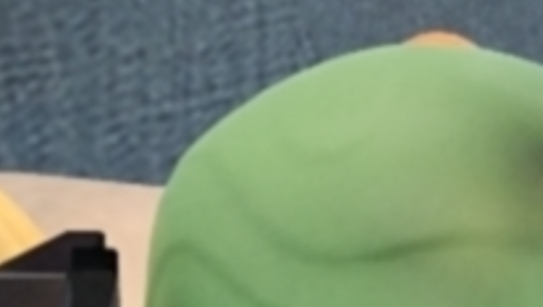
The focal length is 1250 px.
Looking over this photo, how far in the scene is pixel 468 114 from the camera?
0.311 ft

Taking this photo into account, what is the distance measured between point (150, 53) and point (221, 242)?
0.709 ft

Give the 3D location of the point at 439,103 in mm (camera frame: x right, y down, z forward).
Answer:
(13, -4, 96)

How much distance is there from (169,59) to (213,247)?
0.716ft

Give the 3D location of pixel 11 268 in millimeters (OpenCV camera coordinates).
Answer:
(-20, 9, 98)

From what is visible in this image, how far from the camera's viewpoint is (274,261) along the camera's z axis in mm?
93

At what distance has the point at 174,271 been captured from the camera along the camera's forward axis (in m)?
0.10

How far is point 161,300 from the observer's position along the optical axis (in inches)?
4.07

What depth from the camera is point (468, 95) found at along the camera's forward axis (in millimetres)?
97

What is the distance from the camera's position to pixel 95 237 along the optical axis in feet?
0.33

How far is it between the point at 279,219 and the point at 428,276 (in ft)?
0.04

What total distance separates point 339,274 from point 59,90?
0.709ft

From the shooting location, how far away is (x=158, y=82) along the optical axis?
0.31 meters

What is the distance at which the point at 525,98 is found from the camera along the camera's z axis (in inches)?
3.85
